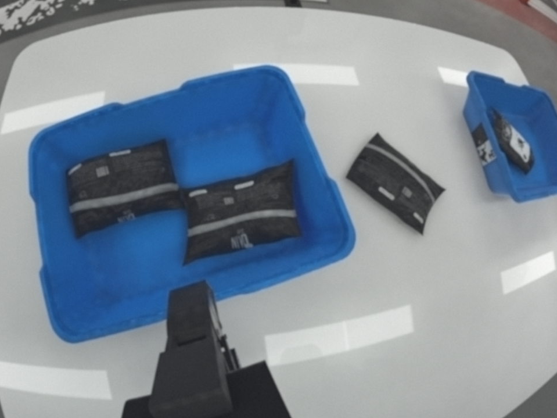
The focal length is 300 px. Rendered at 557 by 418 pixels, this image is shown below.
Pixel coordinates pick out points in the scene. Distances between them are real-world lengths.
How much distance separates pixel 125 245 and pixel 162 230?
5.0 cm

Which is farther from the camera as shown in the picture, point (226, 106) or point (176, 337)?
point (226, 106)

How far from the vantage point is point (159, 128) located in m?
0.339

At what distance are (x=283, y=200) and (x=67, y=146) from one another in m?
0.268

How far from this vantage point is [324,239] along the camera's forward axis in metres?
0.320

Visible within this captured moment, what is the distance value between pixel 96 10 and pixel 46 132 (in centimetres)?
168.0

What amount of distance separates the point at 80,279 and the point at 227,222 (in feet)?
0.596

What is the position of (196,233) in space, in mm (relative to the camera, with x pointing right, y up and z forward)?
(-87, -26, 311)

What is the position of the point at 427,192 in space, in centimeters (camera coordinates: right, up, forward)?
(20.8, 2.3, 38.5)

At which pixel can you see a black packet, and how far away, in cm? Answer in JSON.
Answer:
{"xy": [256, 208], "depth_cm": 31.3}

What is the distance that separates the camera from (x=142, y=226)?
0.333m

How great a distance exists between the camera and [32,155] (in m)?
0.257

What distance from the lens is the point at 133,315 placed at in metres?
0.251

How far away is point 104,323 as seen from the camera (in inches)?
9.56

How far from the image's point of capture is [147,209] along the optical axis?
0.319 m

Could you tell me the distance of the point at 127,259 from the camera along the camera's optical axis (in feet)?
1.048

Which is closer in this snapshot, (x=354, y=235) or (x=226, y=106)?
(x=354, y=235)
